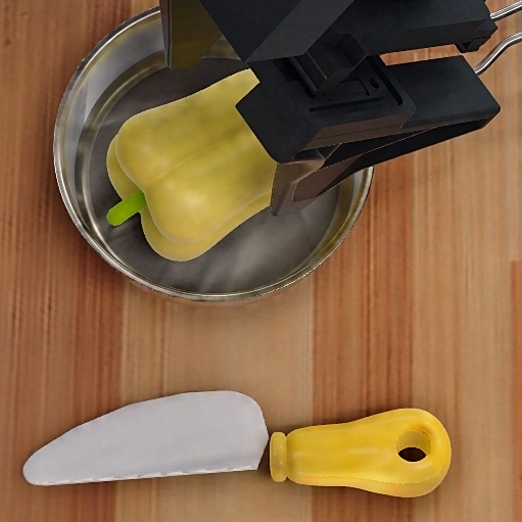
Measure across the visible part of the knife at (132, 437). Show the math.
Physical span ≈ 6.8 cm
Opposite edges: (47, 444), (266, 427)
Span in pixels = √((266 - 47)² + (444 - 427)²) = 220 px
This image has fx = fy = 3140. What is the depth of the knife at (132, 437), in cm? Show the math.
Distance = focal length × physical span / span in pixels = 3140 × 6.8 / 220 = 97.1 cm
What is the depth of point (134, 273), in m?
0.958
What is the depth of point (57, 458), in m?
0.967
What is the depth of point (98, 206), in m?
0.994
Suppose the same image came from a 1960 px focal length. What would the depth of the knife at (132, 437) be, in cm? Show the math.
Distance = focal length × physical span / span in pixels = 1960 × 6.8 / 220 = 60.6 cm
